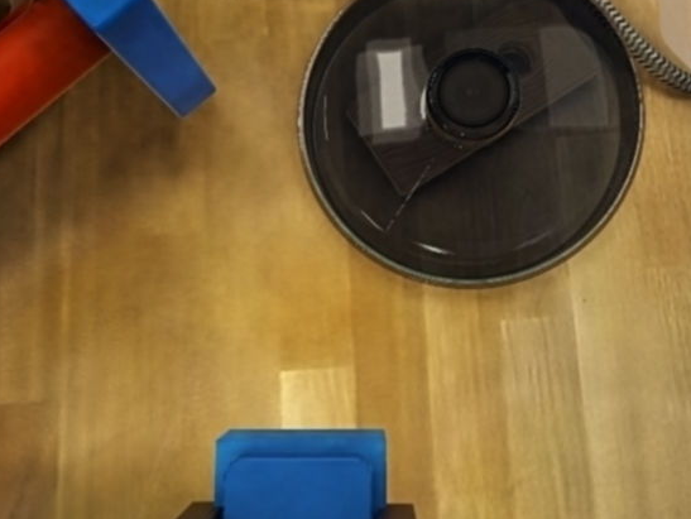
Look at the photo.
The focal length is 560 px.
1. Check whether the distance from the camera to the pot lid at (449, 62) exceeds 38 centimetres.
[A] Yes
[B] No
B
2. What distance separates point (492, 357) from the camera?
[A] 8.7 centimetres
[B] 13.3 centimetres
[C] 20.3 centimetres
C
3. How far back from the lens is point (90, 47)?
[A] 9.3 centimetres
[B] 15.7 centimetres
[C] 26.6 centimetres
B
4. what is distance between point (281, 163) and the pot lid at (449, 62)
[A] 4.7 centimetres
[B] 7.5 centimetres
B
